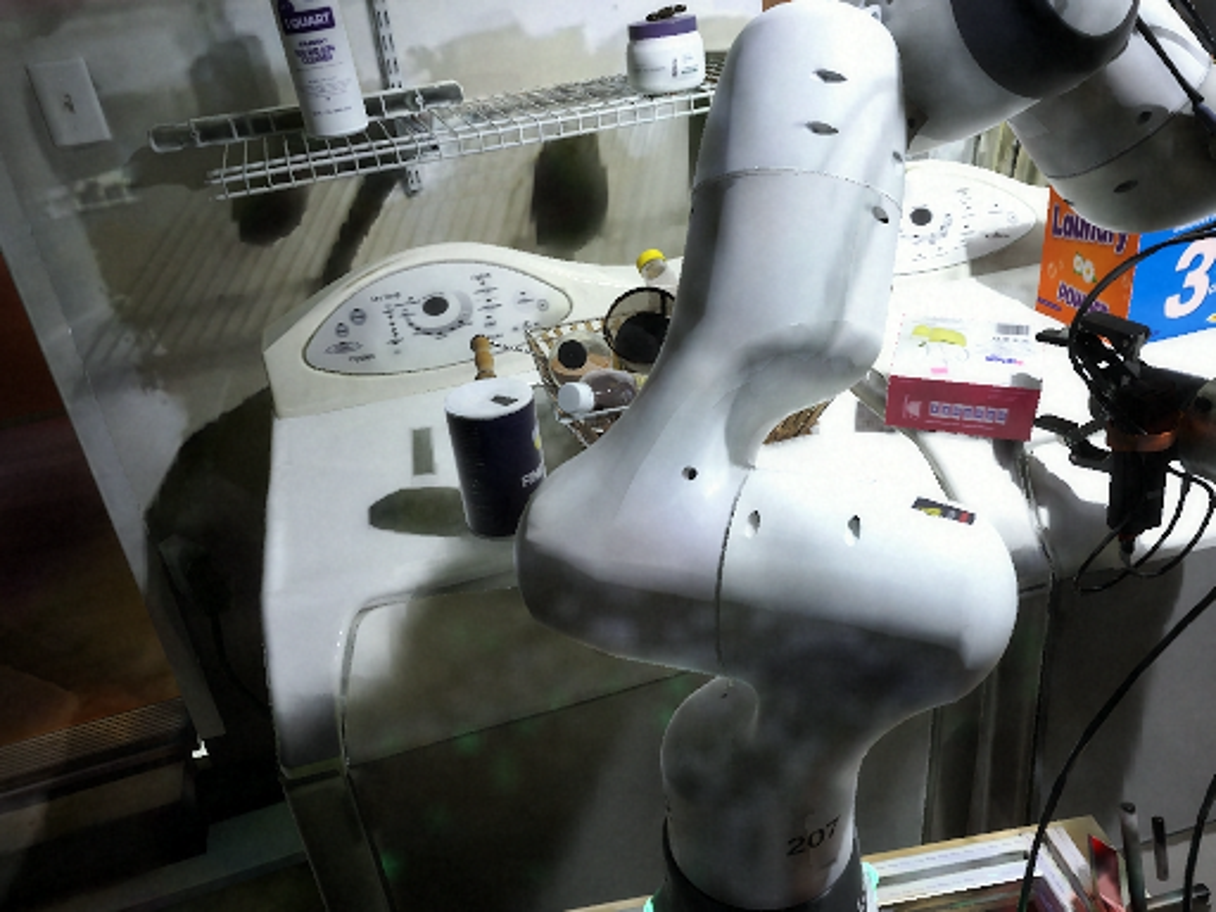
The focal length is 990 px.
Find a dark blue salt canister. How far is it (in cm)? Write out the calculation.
Pixel: (509, 426)
Edge pixels: (485, 380), (510, 540)
Span in the image = √((510 − 485)² + (540 − 380)²) = 162 px
True span ≈ 15.7 cm
Depth = focal length × true span ÷ span in the image = 990 × 15.7 ÷ 162 = 95.9 cm
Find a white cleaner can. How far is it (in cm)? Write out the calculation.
Pixel: (321, 29)
Edge pixels: (289, 73), (351, 57)
Span in the image = √((351 − 289)² + (73 − 57)²) = 64 px
True span ≈ 7.9 cm
Depth = focal length × true span ÷ span in the image = 990 × 7.9 ÷ 64 = 122.2 cm
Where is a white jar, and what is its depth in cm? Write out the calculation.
Pixel: (687, 70)
Edge pixels: (627, 70), (705, 58)
Span in the image = √((705 − 627)² + (70 − 58)²) = 79 px
True span ≈ 10.1 cm
Depth = focal length × true span ÷ span in the image = 990 × 10.1 ÷ 79 = 126.6 cm
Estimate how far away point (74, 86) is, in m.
1.324
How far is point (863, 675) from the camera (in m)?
0.447
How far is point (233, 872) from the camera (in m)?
1.736
